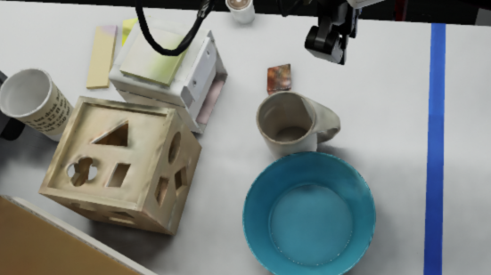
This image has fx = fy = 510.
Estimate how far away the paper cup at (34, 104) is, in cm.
77.0
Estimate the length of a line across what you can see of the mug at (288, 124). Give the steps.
Physical size ≈ 9.8 cm
Opposite edges: (262, 138), (325, 106)
Size in the image = √((325 - 262)² + (138 - 106)²) = 71 px
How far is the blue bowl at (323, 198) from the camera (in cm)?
67.9
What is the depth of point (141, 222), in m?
0.694
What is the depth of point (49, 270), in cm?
59.0
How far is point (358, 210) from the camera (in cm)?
70.1
